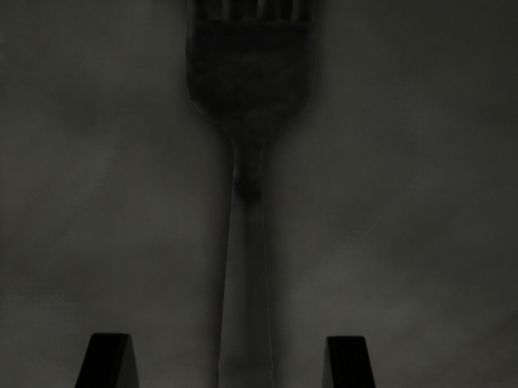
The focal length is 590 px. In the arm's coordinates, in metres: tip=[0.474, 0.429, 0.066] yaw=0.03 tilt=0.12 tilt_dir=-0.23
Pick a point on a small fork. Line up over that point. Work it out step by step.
Small fork: pixel (256, 67)
Going straight down, the gripper lands at: (216, 214)
Gap right in the picture ≈ 0.010 m
Gap up in the picture ≈ 0.041 m
Picture right, in the arm's axes = (cos(yaw), sin(yaw)) = (cos(0.03), sin(0.03)) = (1.000, 0.030)
Picture up, in the arm's axes = (-sin(yaw), cos(yaw)) = (-0.030, 1.000)
Move = gap right · picture right + gap up · picture up = 0.010 · (1.000, 0.030) + 0.041 · (-0.030, 1.000) = (0.009, 0.041) m
Target = tip + move = (0.474, 0.429) + (0.009, 0.041) = (0.483, 0.470) m
Length of the move = √(0.009² + 0.041²) = 0.042 m
Lined up before the move (within 0.02 m)? 0.042 ≥ 0.02, so no
